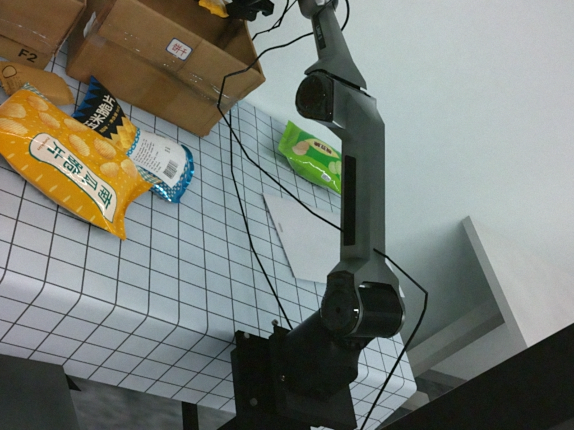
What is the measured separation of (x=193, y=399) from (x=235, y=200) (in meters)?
0.353

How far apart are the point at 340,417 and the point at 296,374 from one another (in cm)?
9.4

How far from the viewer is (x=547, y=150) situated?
66.37 inches

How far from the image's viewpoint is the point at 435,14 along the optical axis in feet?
4.286

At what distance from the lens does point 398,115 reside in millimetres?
1500

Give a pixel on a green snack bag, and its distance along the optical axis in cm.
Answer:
(319, 166), 132.4 cm

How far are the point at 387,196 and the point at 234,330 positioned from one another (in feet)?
2.895

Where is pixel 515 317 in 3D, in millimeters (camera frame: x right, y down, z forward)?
(582, 261, 1604)

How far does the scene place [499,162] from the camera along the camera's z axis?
1688mm

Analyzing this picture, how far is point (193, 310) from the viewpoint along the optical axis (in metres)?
0.909

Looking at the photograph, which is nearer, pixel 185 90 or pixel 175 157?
pixel 175 157

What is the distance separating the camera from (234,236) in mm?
1082

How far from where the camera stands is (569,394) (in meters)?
0.222

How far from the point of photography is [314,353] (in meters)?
0.764

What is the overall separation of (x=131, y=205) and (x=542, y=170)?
123.5 cm

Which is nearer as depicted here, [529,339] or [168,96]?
[168,96]

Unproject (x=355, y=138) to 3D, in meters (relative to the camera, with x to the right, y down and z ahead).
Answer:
(0.086, -0.096, 0.789)

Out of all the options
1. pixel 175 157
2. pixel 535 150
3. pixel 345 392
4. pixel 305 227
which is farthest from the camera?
pixel 535 150
